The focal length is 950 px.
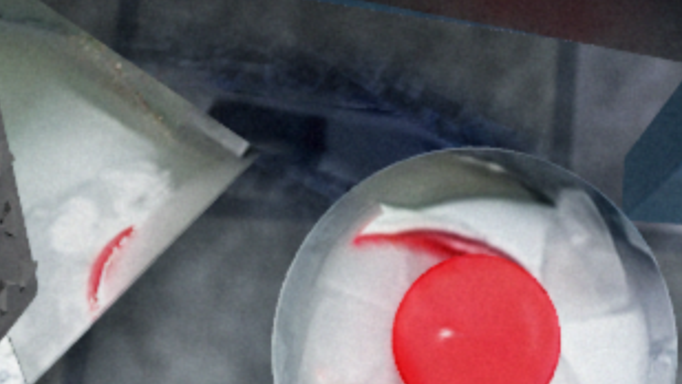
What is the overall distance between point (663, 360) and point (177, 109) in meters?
0.245

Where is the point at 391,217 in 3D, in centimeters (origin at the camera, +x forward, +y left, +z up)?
(27.2, -1.5, -0.7)

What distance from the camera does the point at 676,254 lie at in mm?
472

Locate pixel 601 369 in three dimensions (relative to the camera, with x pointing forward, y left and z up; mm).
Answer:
(254, -71, -49)

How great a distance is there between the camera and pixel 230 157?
17.32 inches

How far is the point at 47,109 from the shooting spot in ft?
1.352

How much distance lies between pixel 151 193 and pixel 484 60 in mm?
188

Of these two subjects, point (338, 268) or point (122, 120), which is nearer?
point (338, 268)

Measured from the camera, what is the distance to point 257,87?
518 millimetres

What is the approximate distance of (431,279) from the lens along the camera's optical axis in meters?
0.230

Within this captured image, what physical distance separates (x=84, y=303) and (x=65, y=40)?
0.376ft

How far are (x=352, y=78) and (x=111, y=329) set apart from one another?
179 mm

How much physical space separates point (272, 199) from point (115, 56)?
123 millimetres

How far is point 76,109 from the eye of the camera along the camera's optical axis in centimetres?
41.6

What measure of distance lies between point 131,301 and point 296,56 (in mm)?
154

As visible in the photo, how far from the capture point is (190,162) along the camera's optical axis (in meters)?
0.435

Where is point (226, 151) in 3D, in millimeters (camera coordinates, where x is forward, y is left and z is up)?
(439, 51, 18)

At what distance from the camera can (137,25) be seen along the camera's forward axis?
53.3 centimetres

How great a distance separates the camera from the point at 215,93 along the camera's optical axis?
20.47 inches
